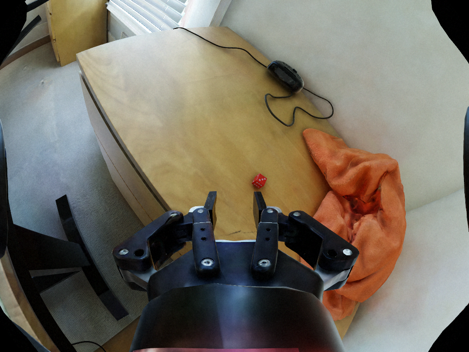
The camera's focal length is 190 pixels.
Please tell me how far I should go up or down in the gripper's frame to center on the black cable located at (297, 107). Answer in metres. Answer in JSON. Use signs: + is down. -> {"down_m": -0.107}
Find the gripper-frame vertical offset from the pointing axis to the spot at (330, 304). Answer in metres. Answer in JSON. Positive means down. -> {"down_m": 0.222}
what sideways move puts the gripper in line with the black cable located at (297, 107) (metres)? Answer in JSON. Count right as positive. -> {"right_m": 0.156}
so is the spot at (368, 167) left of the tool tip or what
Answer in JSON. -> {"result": false}
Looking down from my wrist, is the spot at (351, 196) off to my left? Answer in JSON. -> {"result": false}
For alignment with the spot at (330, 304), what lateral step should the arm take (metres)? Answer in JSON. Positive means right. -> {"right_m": 0.173}
